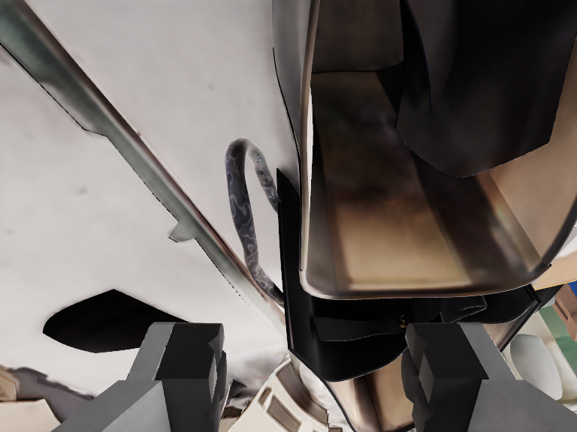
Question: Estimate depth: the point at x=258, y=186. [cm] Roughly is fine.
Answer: 47 centimetres

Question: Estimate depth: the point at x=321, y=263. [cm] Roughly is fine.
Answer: 23 centimetres

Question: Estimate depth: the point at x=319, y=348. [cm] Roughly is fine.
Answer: 34 centimetres

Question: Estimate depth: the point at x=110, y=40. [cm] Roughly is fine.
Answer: 34 centimetres

